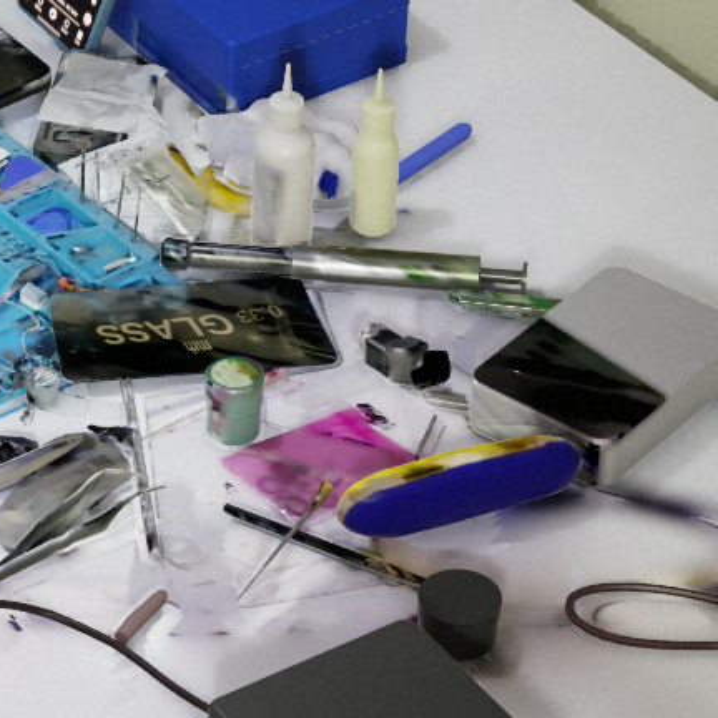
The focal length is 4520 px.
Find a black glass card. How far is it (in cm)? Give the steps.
Pixel: (178, 316)
Edge pixels: (55, 339), (320, 319)
Size in the image = sqrt((320 - 55)^2 + (339 - 319)^2) = 266 px
Physical size: about 14.7 cm
Distance = focal length * physical size / size in the image = 4520 * 14.7 / 266 = 249.8 cm
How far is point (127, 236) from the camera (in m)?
2.507
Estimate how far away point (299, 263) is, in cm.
248.3
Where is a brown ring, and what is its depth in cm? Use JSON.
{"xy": [685, 594], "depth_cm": 228.8}
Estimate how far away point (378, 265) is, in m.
2.479
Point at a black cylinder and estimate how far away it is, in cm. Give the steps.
Pixel: (449, 604)
Edge pixels: (459, 568), (459, 661)
Size in the image = 661 - 568 = 93 px
Physical size: about 4.8 cm
Distance = focal length * physical size / size in the image = 4520 * 4.8 / 93 = 233.3 cm
